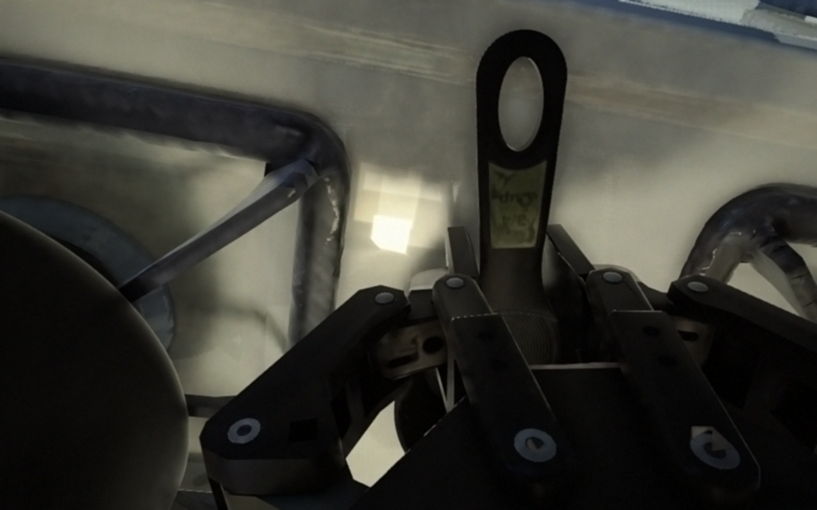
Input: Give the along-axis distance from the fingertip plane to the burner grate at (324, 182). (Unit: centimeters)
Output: 1.3 centimeters
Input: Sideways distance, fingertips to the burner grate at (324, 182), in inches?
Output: left 2.5 inches
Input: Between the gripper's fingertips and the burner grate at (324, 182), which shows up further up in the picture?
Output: the burner grate at (324, 182)
